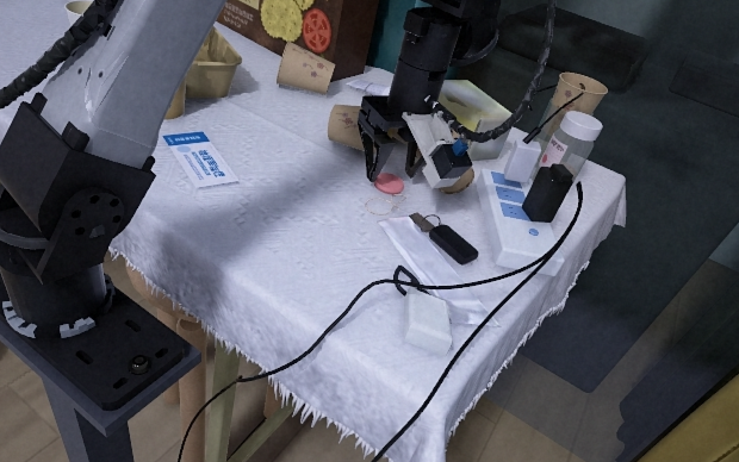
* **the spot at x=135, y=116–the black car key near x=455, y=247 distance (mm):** 366
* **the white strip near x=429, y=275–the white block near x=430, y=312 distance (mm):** 78
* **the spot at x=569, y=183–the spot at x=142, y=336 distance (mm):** 477
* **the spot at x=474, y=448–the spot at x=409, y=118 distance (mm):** 963
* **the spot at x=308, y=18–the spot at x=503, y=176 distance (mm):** 446
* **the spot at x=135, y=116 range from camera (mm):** 315
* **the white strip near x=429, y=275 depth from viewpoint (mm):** 542
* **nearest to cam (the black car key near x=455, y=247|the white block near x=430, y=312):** white block
